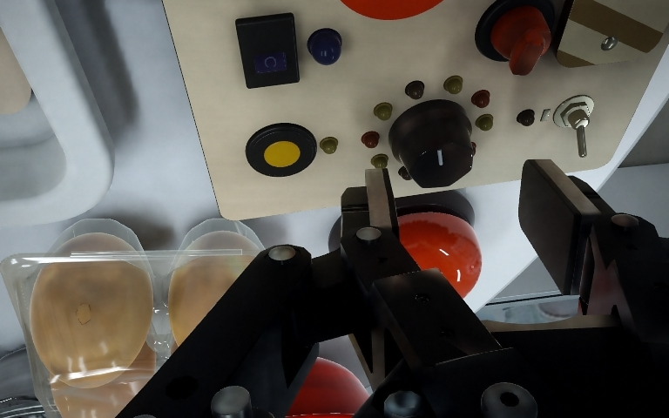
Out of point x=368, y=273 and point x=28, y=398, the one further from the camera is point x=28, y=398.
The camera's distance to point x=502, y=294 is greater than its distance to point x=555, y=150 by 1.011m.
The range from the camera to point x=42, y=122 is 0.194m.
The actual distance between point x=42, y=122 and point x=502, y=294 is close to 1.142m.
From the viewpoint of this photo, point x=236, y=348 is 0.096m away.
Along the camera's viewing axis, point x=46, y=219 is 0.193m out.
